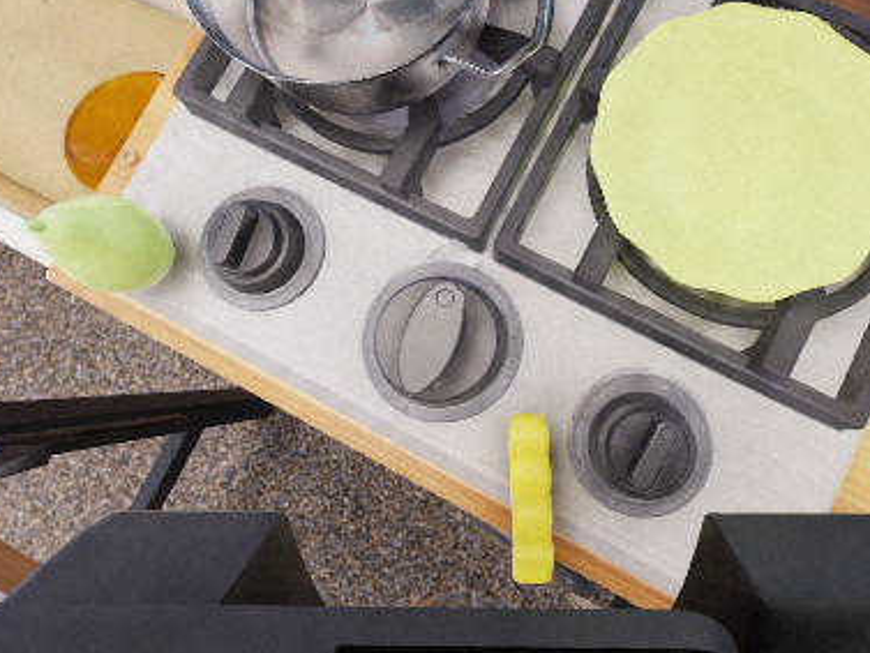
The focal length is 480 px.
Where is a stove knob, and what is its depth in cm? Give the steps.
Position in the image: (421, 324)
Endpoints: (392, 389), (486, 295)
Apparent size = sqrt((486 - 392)**2 + (389 - 295)**2) = 133 px
Actual size ~ 4.5 cm
Distance = focal length * actual size / apparent size = 480 * 4.5 / 133 = 16.2 cm
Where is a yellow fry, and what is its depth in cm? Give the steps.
Position in the image: (527, 428)
Endpoints: (527, 413), (534, 583)
Apparent size = sqrt((534 - 527)**2 + (583 - 413)**2) = 170 px
Actual size ~ 5.4 cm
Distance = focal length * actual size / apparent size = 480 * 5.4 / 170 = 15.2 cm
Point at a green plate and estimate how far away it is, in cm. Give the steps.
Position in the image: (765, 151)
Endpoints: (636, 48), (868, 253)
Apparent size = sqrt((868 - 636)**2 + (253 - 48)**2) = 310 px
Actual size ~ 9.5 cm
Distance = focal length * actual size / apparent size = 480 * 9.5 / 310 = 14.7 cm
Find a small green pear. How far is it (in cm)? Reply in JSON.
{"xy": [128, 254], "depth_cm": 16.0}
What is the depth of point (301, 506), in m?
0.71
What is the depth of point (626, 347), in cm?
17.3
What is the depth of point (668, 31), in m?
0.16
